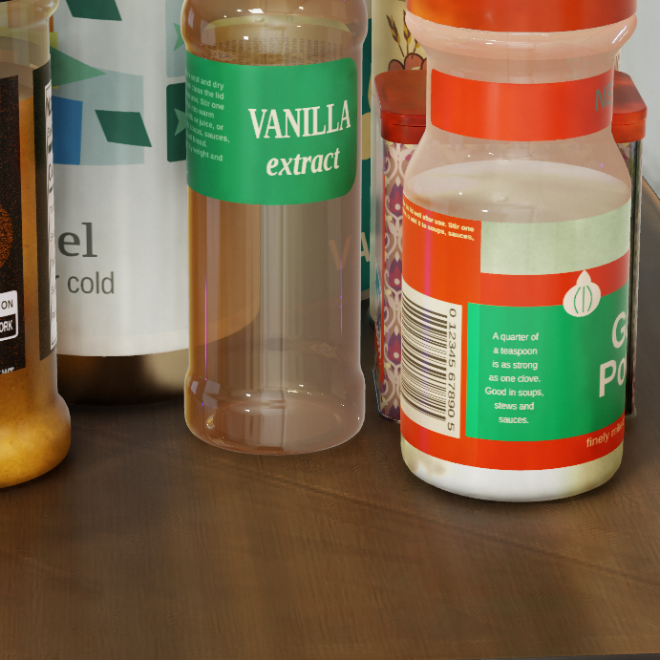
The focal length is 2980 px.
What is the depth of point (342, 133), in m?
0.698
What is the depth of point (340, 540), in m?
0.664
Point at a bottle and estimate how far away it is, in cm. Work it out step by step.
Location: (259, 339)
Opposite edges: (187, 191), (361, 191)
Apparent span = 361 - 187 = 174 px
Real span ≈ 4.1 cm
Depth = focal length × real span / apparent span = 2980 × 4.1 / 174 = 70.2 cm
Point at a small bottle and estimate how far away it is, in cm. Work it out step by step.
Location: (480, 194)
Opposite edges: (402, 255), (629, 258)
Apparent span = √((629 - 402)² + (258 - 255)²) = 227 px
Real span ≈ 5.2 cm
Depth = focal length × real span / apparent span = 2980 × 5.2 / 227 = 68.3 cm
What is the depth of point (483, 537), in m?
0.665
